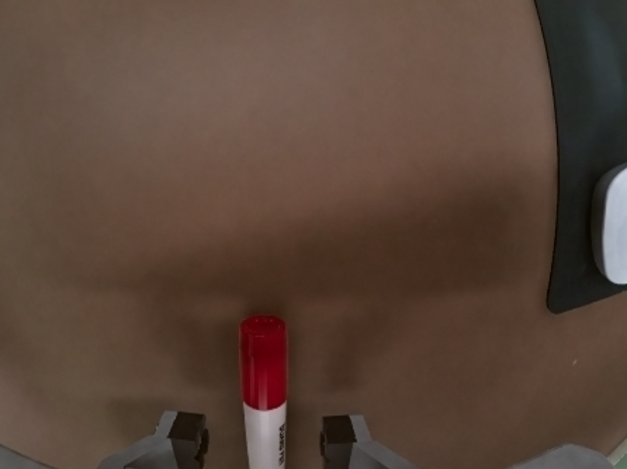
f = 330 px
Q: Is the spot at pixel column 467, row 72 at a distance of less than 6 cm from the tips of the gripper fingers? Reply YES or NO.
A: NO
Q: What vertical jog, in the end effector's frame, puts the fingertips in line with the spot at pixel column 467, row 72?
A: 13.1 cm up
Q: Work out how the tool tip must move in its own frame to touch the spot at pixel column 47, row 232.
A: 8.7 cm to the left / 7.1 cm up / 1.0 cm forward
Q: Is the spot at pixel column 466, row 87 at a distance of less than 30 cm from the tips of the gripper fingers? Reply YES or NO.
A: YES
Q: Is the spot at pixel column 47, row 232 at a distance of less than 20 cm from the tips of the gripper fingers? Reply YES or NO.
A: YES
